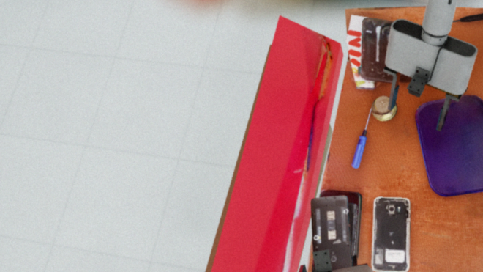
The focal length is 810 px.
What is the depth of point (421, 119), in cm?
163.4
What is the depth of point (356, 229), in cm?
154.1
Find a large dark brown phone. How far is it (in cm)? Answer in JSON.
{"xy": [374, 46], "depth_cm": 171.4}
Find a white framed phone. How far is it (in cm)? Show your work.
Position in the image: (388, 237)
Edges: (371, 234), (410, 235)
Apparent size = sqrt((410 - 371)**2 + (235 - 234)**2) = 39 px
Real size ~ 7.3 cm
Distance from the camera = focal length * real size / apparent size = 810 * 7.3 / 39 = 151.6 cm
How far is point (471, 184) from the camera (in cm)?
155.5
